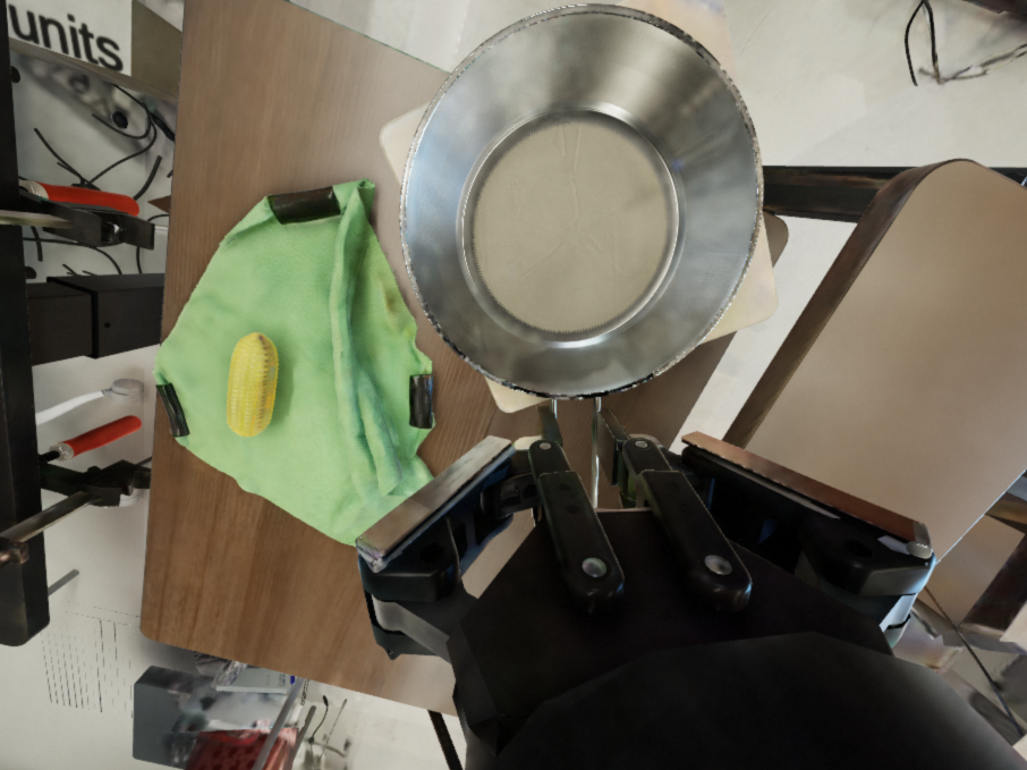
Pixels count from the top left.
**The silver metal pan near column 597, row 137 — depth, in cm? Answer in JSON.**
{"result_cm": 14.5}

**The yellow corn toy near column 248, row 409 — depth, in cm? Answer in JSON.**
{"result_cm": 28.0}

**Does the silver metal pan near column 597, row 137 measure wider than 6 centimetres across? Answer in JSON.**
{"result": true}

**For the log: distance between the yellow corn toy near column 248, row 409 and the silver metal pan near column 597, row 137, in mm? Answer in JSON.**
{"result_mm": 303}

